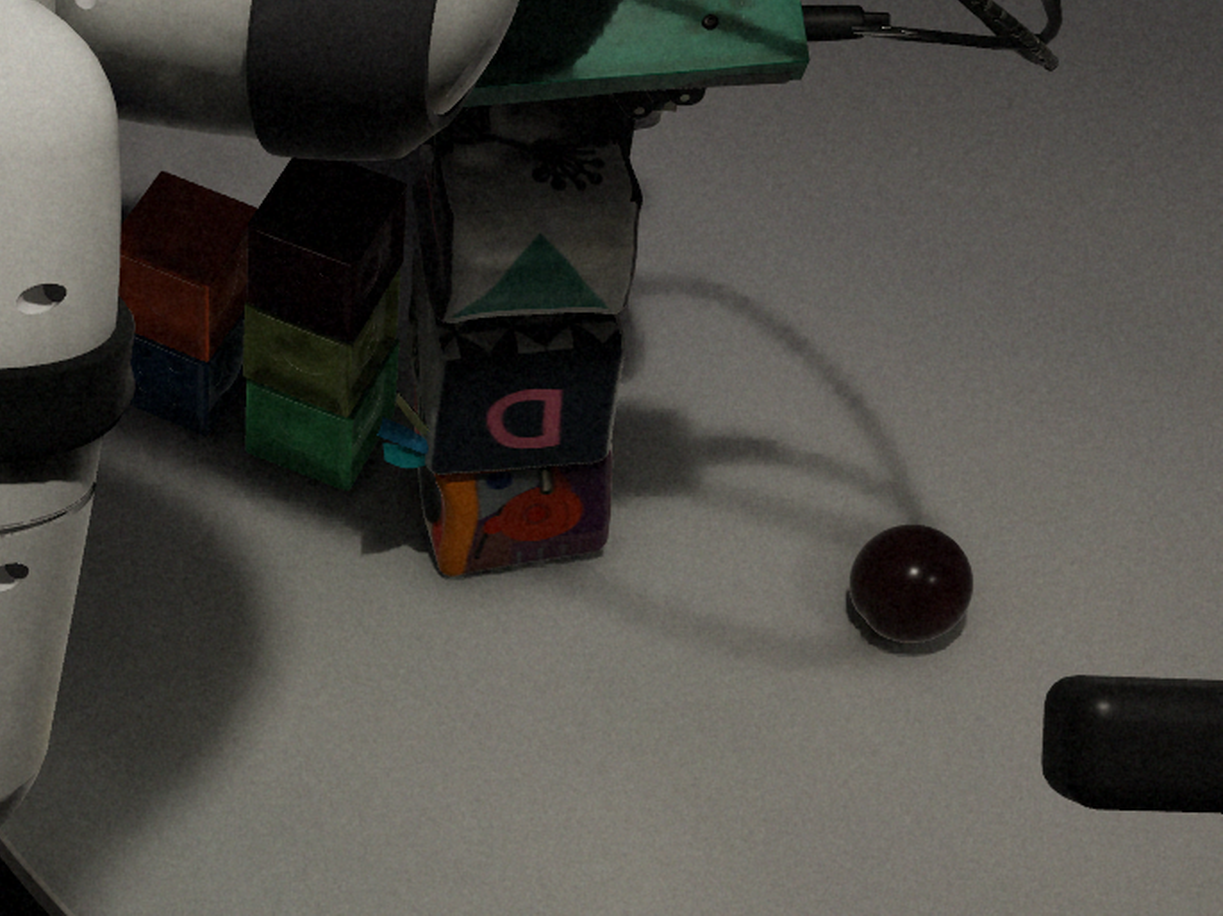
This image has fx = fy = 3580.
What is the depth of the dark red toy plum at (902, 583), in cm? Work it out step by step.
Actual size ≈ 5.4 cm
Edge pixels: (850, 583), (972, 583)
Apparent size = 972 − 850 = 122 px
Distance = focal length × actual size / apparent size = 3580 × 5.4 / 122 = 158.5 cm
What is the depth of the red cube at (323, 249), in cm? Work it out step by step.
Actual size ≈ 7.5 cm
Edge pixels: (296, 321), (355, 164)
Apparent size = √((355 − 296)² + (321 − 164)²) = 168 px
Distance = focal length × actual size / apparent size = 3580 × 7.5 / 168 = 159.8 cm
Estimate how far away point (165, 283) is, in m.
1.629
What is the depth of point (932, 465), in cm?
168.3
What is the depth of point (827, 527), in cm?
165.6
